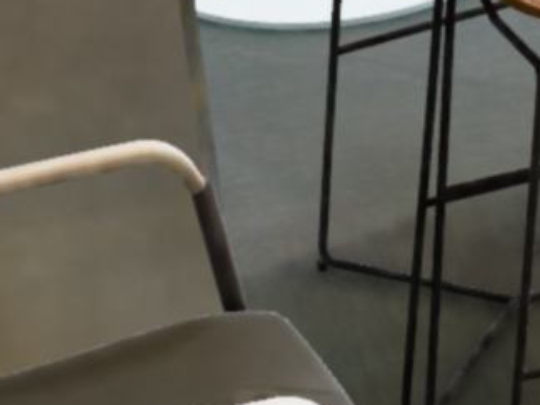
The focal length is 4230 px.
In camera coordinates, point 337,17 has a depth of 5.15 m.
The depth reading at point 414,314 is 4.89 m.
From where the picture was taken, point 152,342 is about 4.30 m away.
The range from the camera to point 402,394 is 4.95 m.
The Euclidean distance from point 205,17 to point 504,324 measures 0.99 m.
